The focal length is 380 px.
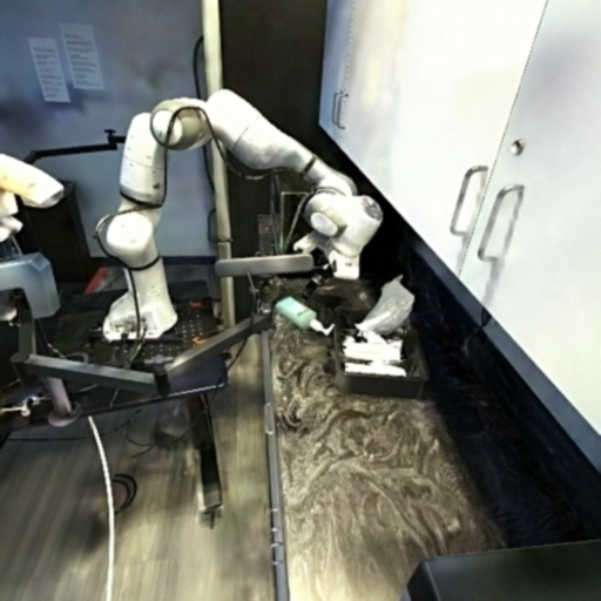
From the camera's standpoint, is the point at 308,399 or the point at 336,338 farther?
the point at 336,338

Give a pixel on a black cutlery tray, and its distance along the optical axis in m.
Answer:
[371, 385], 0.996 m

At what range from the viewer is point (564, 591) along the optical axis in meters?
0.303

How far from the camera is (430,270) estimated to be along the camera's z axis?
4.559ft

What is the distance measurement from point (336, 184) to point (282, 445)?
0.640 metres

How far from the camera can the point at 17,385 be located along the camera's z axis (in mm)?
1050

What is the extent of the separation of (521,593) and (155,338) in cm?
109.8

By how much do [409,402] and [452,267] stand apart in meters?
0.484

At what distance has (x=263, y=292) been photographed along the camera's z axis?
0.686 metres

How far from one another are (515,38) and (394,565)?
0.838m

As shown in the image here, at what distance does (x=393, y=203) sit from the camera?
35.52 inches

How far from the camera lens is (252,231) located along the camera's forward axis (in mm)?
2065

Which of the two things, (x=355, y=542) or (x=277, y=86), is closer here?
(x=355, y=542)

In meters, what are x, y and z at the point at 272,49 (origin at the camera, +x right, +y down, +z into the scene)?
(-0.116, -1.053, 1.614)

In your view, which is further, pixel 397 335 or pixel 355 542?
pixel 397 335

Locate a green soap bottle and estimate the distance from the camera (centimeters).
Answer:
(304, 316), 122.7 centimeters

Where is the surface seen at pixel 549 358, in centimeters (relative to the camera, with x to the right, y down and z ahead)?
(28.8, 6.7, 44.3)

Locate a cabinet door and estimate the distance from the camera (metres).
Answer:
(447, 46), 0.645 metres

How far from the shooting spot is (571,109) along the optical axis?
40.5cm

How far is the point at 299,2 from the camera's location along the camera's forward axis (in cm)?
153.6
